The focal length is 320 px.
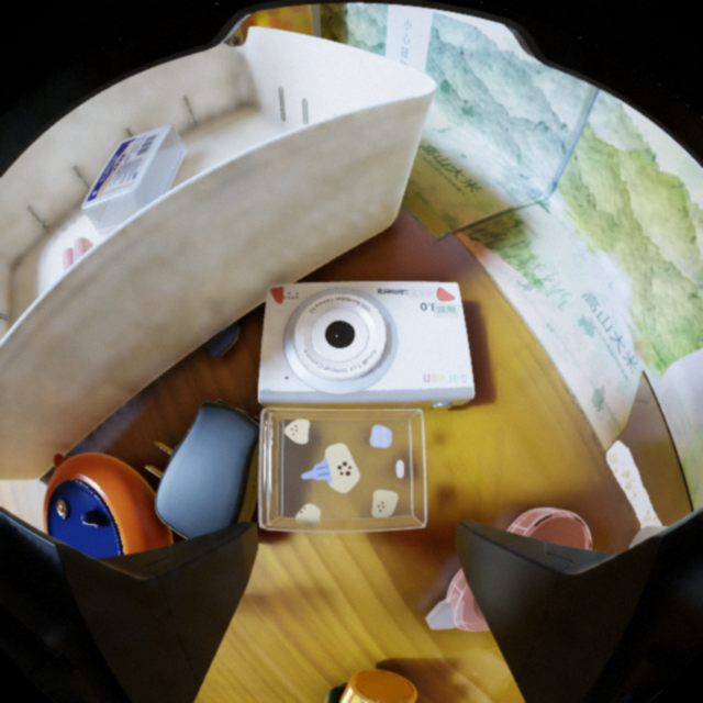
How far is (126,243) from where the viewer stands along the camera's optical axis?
0.074 m

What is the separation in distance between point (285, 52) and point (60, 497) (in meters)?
0.304

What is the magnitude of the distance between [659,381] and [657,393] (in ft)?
0.033

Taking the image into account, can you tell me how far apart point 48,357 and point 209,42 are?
124mm

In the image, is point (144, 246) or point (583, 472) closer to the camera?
point (144, 246)

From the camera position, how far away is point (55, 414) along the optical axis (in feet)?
0.325

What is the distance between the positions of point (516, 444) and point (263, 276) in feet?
0.473

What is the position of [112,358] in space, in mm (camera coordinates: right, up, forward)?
(-100, -3, 107)

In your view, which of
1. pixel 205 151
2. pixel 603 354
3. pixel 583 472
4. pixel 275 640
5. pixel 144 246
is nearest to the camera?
pixel 144 246

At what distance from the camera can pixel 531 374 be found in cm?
14.8

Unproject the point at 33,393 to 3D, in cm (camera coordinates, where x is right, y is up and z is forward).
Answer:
(-12.8, -1.7, 8.1)

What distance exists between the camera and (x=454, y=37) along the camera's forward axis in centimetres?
15.7

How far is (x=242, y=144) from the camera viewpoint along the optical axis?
21.3 centimetres

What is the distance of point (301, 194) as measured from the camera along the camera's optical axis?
0.354ft

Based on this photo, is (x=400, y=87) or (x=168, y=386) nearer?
(x=400, y=87)

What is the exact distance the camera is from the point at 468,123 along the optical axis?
0.214 meters

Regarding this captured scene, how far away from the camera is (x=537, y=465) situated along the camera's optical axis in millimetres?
132

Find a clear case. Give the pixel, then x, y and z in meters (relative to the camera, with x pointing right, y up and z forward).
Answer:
(302, 489), at (-0.017, -0.049, 0.105)
